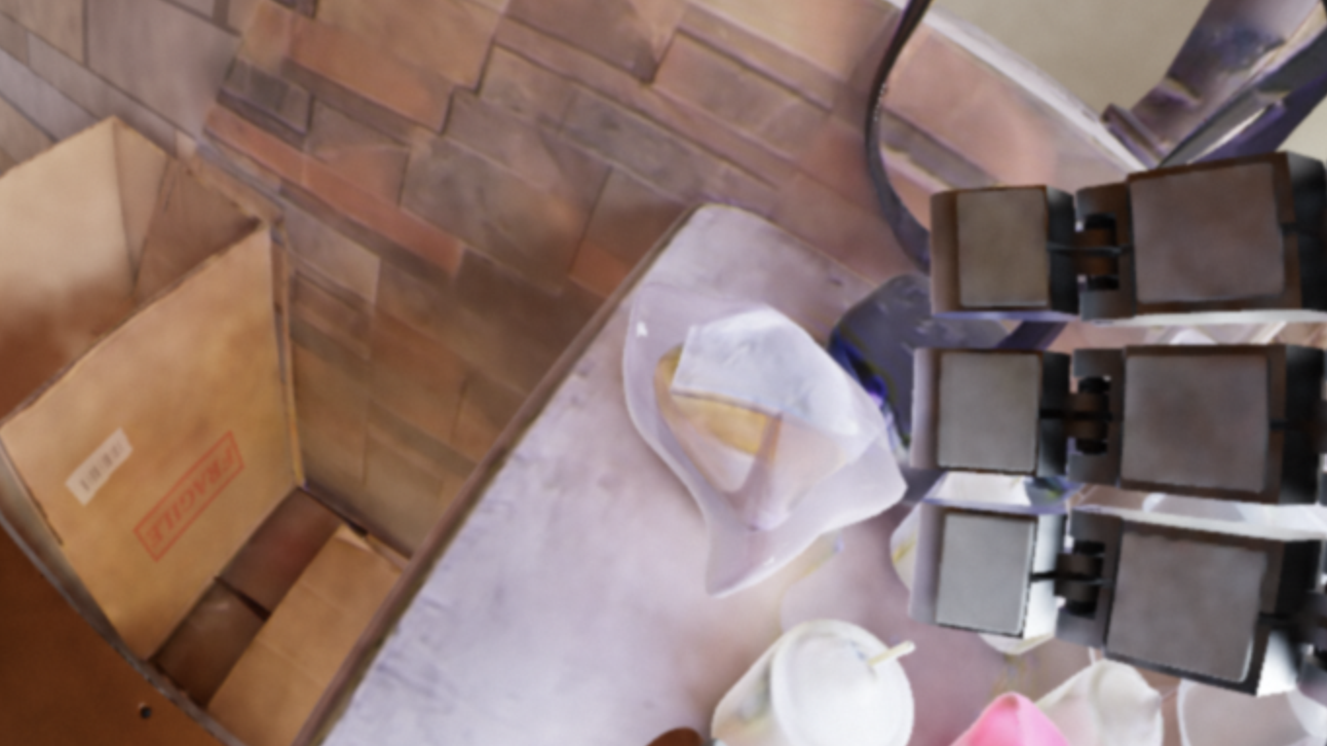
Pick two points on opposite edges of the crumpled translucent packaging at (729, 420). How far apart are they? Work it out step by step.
Real span ≈ 6.7 cm
Edges: (657, 451), (845, 372)
Apparent span = √((845 - 657)² + (451 - 372)²) = 204 px
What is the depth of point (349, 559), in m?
0.632
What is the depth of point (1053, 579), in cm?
15.0
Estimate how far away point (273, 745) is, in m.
0.480
